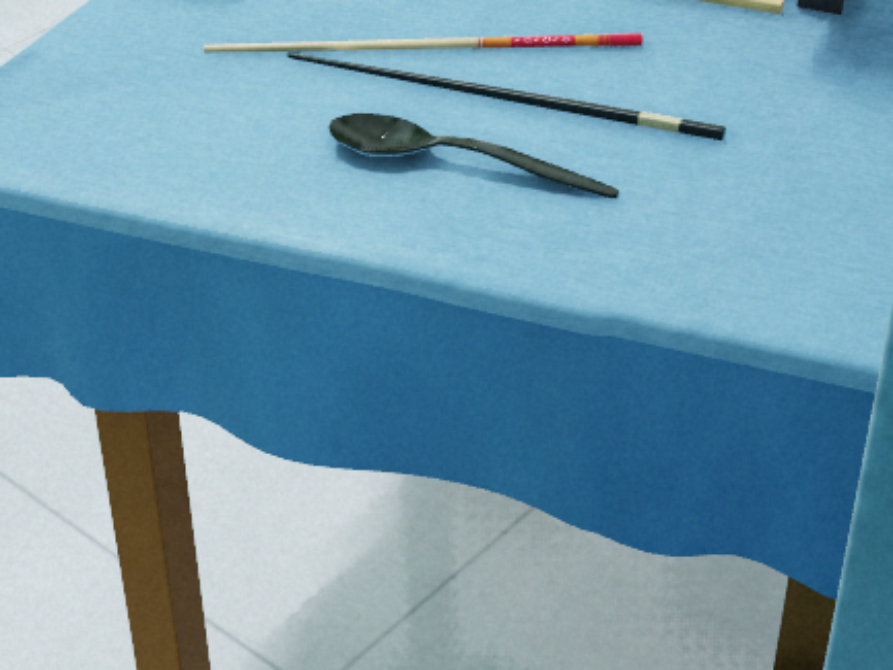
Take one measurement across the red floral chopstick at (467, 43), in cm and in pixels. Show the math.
True span: about 23.2 cm
Edges: (204, 50), (643, 39)
Span in pixels = sqrt((643 - 204)^2 + (50 - 39)^2) = 439 px
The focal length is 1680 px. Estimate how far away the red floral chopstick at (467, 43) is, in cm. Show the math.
Distance = focal length * true span / span in pixels = 1680 * 23.2 / 439 = 88.8 cm
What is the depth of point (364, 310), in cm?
75.4
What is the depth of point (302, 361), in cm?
78.7
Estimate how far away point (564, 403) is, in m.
0.73
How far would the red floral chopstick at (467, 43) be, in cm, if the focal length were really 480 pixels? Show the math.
Distance = focal length * true span / span in pixels = 480 * 23.2 / 439 = 25.4 cm
